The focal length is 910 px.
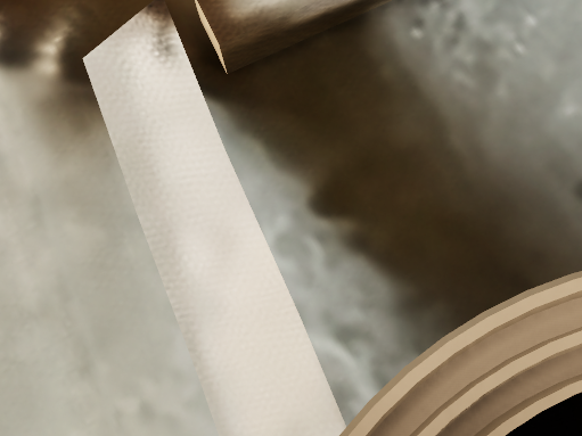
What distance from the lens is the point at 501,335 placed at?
0.10m

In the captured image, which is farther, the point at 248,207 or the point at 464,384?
the point at 248,207

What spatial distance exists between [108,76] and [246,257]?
4.26 inches

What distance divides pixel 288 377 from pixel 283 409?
0.043 feet

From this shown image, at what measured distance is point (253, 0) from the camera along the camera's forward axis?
527mm

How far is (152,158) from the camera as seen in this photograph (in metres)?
0.41

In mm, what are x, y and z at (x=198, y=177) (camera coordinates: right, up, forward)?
(-41, 18, 405)

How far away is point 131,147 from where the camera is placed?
0.41 meters

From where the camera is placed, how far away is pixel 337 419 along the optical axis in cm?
37.2

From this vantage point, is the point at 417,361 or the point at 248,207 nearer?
the point at 417,361

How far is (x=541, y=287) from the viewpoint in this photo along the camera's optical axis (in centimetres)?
9.3

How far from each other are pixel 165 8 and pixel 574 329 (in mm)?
363

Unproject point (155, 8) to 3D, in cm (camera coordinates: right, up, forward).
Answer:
(-6.4, 9.9, 42.9)

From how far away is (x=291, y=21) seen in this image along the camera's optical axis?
535 millimetres

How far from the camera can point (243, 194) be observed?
0.40 meters
